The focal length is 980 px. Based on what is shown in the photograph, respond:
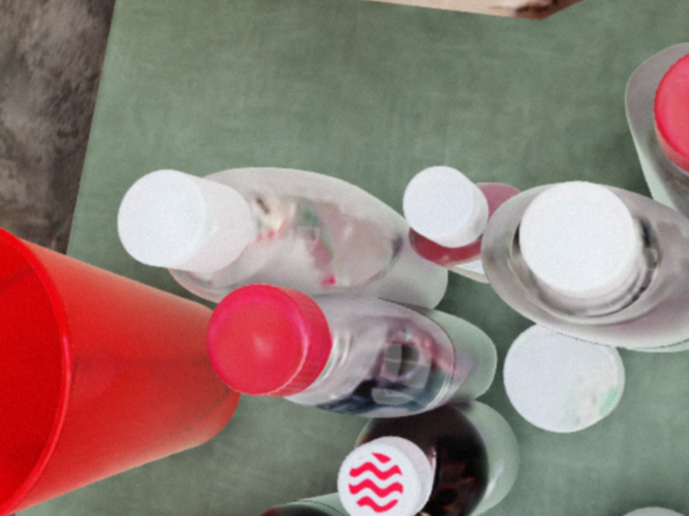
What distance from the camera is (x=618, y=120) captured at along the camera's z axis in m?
0.405

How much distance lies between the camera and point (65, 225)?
0.545 metres

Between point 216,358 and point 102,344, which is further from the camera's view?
point 102,344

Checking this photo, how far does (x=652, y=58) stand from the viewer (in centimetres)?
29.6

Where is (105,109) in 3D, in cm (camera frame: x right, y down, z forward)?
(-12.1, -7.5, 49.2)

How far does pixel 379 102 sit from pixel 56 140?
18.7 centimetres

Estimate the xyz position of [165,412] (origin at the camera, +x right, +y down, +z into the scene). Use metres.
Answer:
(-0.068, 0.058, 0.373)

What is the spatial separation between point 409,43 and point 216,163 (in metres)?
0.108

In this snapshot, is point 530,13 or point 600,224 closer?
point 600,224

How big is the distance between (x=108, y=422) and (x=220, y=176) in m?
0.098

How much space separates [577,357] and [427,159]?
11.6cm

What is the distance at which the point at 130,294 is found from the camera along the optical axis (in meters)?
0.366

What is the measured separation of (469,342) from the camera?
1.155 feet

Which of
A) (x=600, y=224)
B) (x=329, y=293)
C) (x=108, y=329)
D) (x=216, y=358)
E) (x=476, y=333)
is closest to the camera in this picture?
(x=600, y=224)

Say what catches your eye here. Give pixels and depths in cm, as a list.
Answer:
- brown bottle (471, 454): 32.1 cm
- clear bottle (351, 338): 29.5 cm

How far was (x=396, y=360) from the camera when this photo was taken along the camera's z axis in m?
0.304

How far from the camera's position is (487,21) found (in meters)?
0.429

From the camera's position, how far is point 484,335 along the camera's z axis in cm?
39.5
